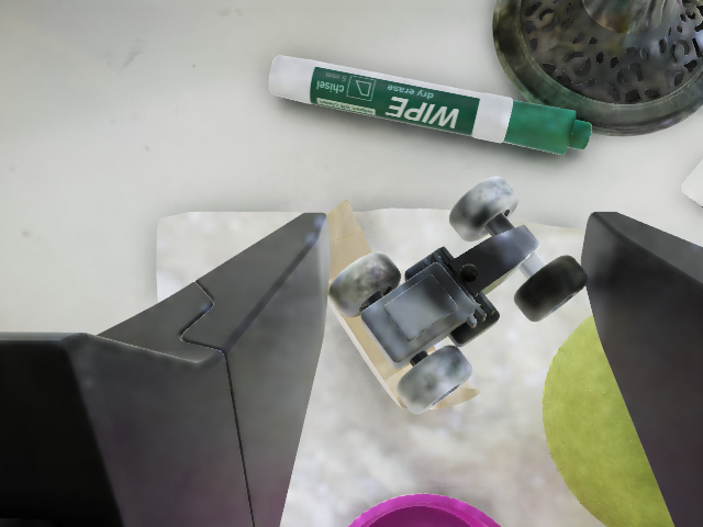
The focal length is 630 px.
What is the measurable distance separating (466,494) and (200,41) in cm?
20.7

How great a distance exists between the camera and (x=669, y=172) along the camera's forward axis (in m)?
0.238

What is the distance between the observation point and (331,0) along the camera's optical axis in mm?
269

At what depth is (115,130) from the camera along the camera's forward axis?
25.8 cm

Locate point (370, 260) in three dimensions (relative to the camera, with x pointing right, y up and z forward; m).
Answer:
(0.003, 0.000, 0.102)

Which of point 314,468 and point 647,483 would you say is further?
point 314,468

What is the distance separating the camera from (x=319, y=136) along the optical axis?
0.252 meters

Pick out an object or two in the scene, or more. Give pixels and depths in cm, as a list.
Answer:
- black candlestick [513,45]: 25.2 cm
- tiny toy buggy [444,311]: 9.8 cm
- green white marker [470,119]: 23.3 cm

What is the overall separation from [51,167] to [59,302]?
5.7cm

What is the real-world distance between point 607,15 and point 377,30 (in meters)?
0.089

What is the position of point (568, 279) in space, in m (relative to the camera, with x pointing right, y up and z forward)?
(0.034, -0.002, 0.098)

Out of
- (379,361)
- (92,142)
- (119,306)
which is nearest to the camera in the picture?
(379,361)

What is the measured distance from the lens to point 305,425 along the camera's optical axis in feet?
0.682

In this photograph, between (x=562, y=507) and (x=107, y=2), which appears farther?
(x=107, y=2)

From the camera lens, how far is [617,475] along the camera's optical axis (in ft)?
0.442

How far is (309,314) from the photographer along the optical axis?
0.091 meters

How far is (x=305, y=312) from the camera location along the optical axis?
0.089 m

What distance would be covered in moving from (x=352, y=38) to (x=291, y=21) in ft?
0.090
